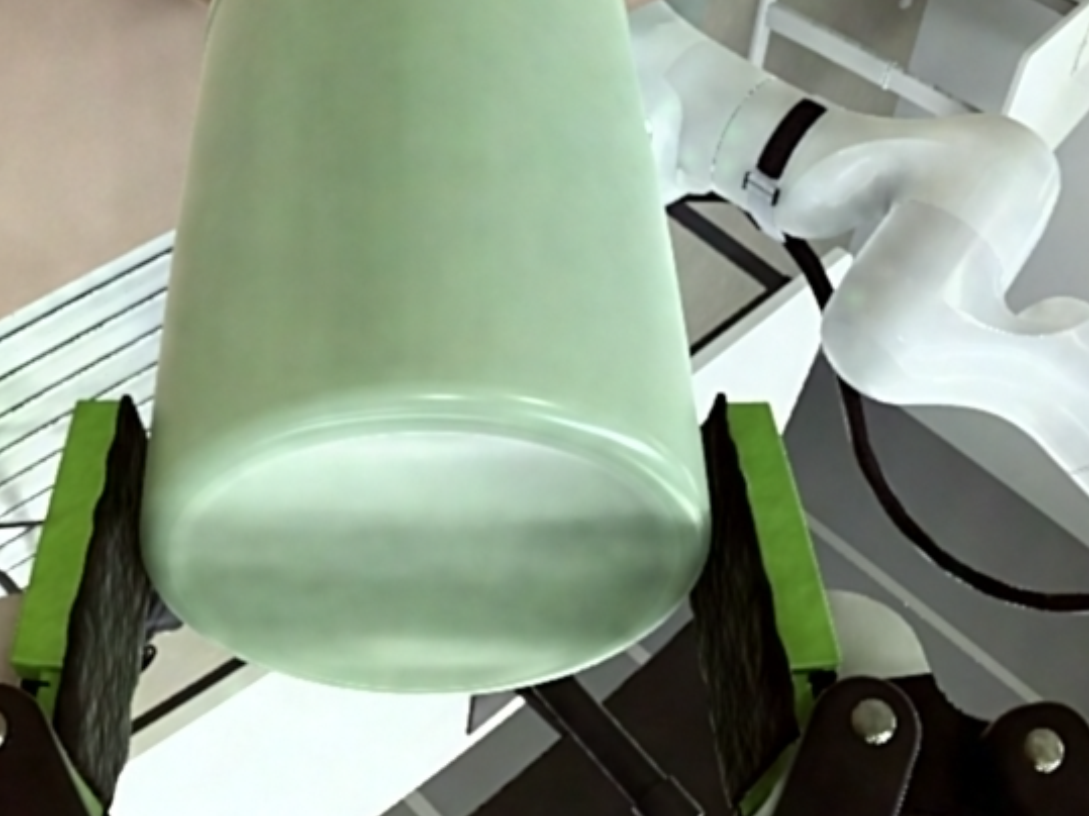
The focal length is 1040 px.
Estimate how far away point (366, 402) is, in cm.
9.5
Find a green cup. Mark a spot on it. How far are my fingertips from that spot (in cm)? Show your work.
Where the fingertips would meet: pixel (421, 413), depth ≈ 13.4 cm
Green cup: pixel (487, 514), depth ≈ 10.8 cm
Ahead = object depth - fingertip depth = 10.8 - 13.4 = -2.6 cm
Right of the fingertips ≈ 0.6 cm
Down from the fingertips ≈ 0.8 cm
Total distance = √(ahead² + right² + down²) = √((-2.6)² + 0.6² + 0.8²) = 2.8 cm
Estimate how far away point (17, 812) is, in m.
0.08
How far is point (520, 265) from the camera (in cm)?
10.6
